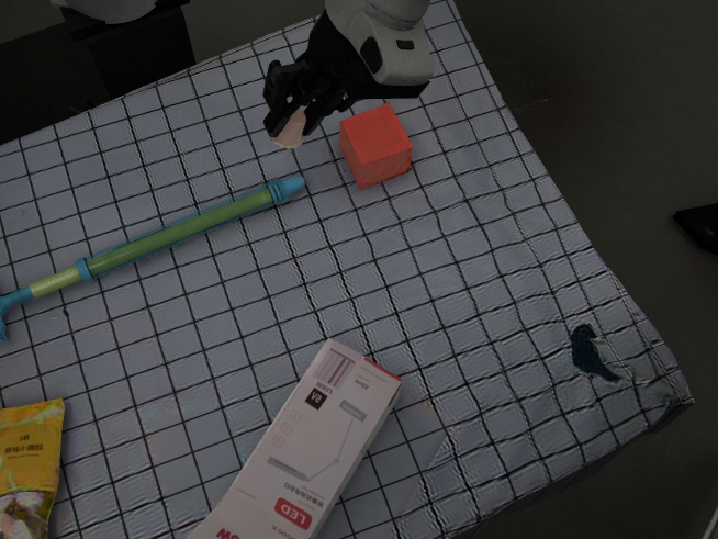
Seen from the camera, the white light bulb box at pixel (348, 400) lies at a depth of 1013mm.
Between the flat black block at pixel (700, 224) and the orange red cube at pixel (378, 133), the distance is 1051mm.
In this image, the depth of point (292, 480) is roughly 980mm.
